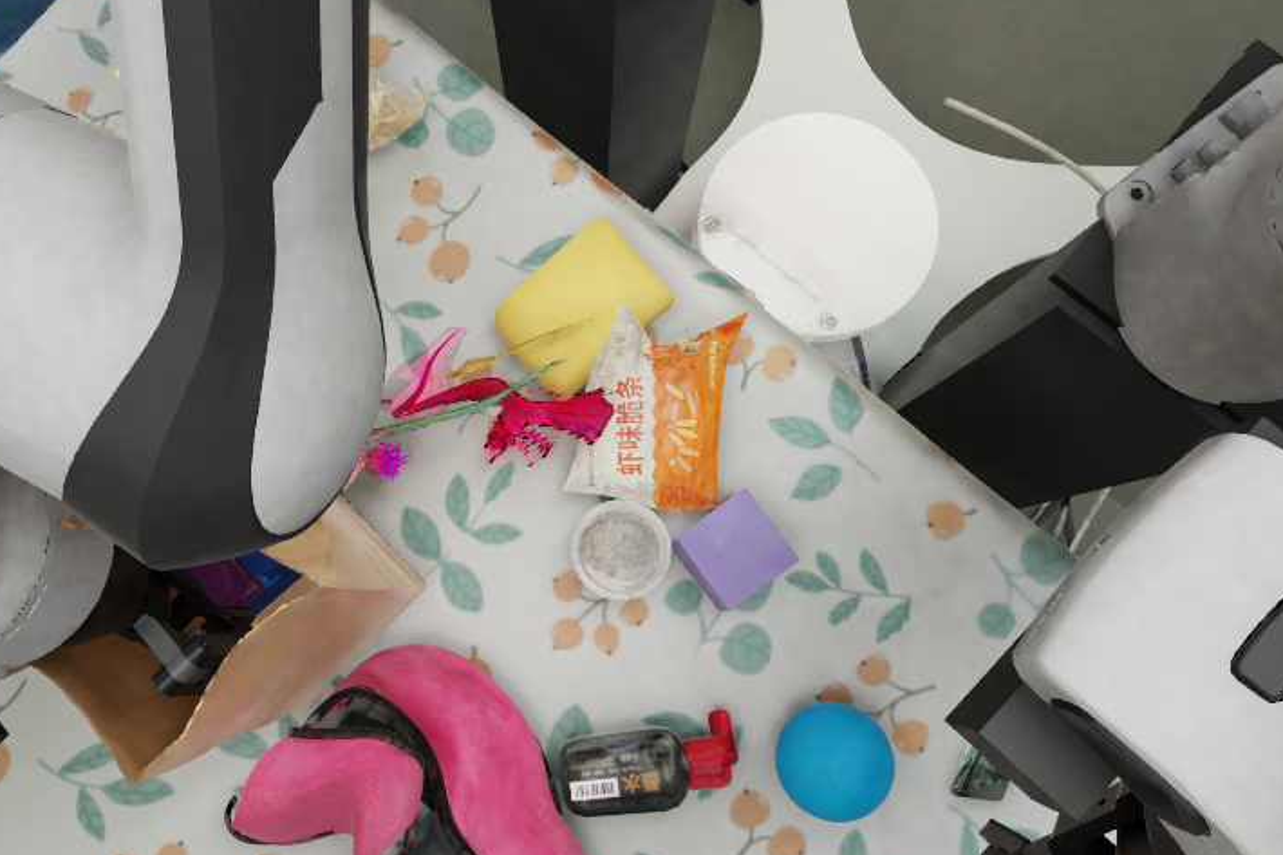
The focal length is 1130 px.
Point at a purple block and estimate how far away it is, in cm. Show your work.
Pixel: (747, 552)
Endpoints: (706, 515), (761, 589)
Apparent size = sqrt((761 - 706)^2 + (589 - 515)^2) = 92 px
True size: about 5.1 cm
Distance from the camera = focal length * true size / apparent size = 1130 * 5.1 / 92 = 62.6 cm
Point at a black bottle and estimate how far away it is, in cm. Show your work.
Pixel: (608, 767)
Endpoints: (562, 780), (688, 764)
Apparent size = sqrt((688 - 562)^2 + (780 - 764)^2) = 127 px
True size: about 7.2 cm
Distance from the camera = focal length * true size / apparent size = 1130 * 7.2 / 127 = 64.1 cm
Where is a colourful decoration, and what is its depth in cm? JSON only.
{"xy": [515, 409], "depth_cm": 66.1}
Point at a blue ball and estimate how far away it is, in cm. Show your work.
Pixel: (855, 761)
Endpoints: (775, 761), (894, 761)
Apparent size = 894 - 775 = 119 px
True size: about 6.3 cm
Distance from the camera = focal length * true size / apparent size = 1130 * 6.3 / 119 = 59.8 cm
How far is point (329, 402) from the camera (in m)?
0.281
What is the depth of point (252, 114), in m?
0.229
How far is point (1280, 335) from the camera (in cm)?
59.7
